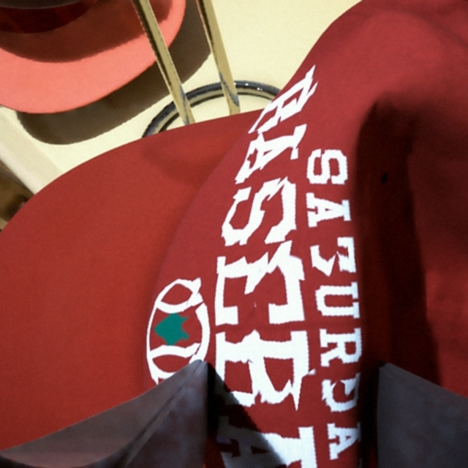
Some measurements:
approach-axis distance from fingertips to the metal stand near column 145, row 8 = 8.4 inches.
the metal stand near column 145, row 8 side relative to gripper (left/right) = Left.
